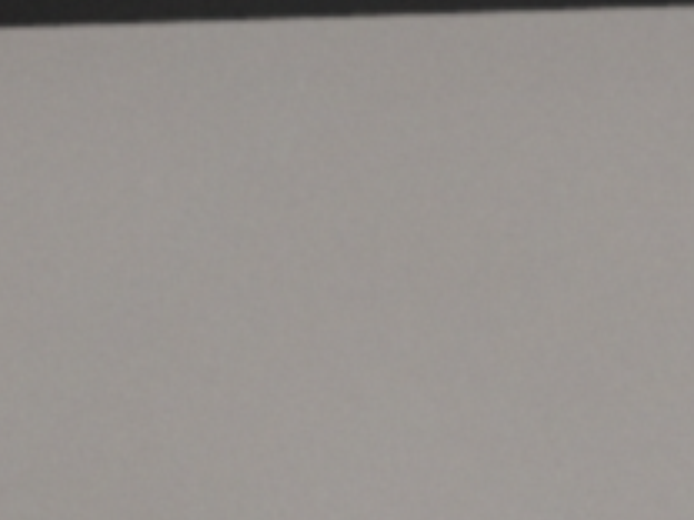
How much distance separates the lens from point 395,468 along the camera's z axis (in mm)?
344

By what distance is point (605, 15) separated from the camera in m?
0.413

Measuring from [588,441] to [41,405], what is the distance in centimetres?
10.7

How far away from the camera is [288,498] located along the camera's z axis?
34.3cm

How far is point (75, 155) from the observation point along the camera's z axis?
40.5 cm

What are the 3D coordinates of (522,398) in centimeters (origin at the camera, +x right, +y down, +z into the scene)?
(3.4, 2.7, 35.0)

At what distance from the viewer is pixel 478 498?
0.337m

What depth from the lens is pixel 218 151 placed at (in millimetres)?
401

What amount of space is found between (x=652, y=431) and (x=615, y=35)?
0.353ft

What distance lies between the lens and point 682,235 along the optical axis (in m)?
0.371

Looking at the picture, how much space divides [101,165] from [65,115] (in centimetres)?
1.8

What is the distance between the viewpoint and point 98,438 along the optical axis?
0.357 metres

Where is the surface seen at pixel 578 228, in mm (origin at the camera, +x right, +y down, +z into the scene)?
(48, -7, 375)

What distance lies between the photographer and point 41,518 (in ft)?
1.140

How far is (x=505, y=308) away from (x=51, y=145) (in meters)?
0.109

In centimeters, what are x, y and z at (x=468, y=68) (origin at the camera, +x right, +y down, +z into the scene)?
(2.7, -4.3, 40.8)
